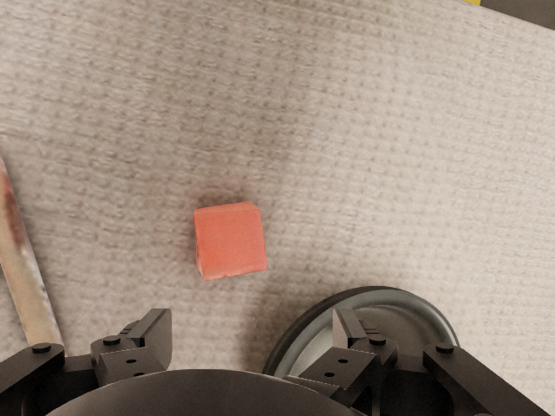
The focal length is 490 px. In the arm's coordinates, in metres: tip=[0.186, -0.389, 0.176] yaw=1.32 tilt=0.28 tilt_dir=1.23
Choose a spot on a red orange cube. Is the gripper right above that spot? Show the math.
Red orange cube: pixel (237, 243)
Spot straight below the gripper: (210, 271)
Offset right in the picture: about 0.010 m
Offset up in the picture: about 0.022 m
Picture right, in the arm's axes = (cos(yaw), sin(yaw)) = (cos(1.32), sin(1.32)) = (0.248, 0.969)
Picture up, in the arm's axes = (-sin(yaw), cos(yaw)) = (-0.969, 0.248)
Move = offset right * picture right + offset up * picture up = 0.010 * (0.248, 0.969) + 0.022 * (-0.969, 0.248) = (-0.019, 0.015) m
Target = tip + move = (0.186, -0.389) + (-0.019, 0.015) = (0.167, -0.374) m
Distance to move = sqrt((-0.019)^2 + 0.015^2) = 0.024 m
Lined up (within 0.02 m)? 0.024 >= 0.02, so no
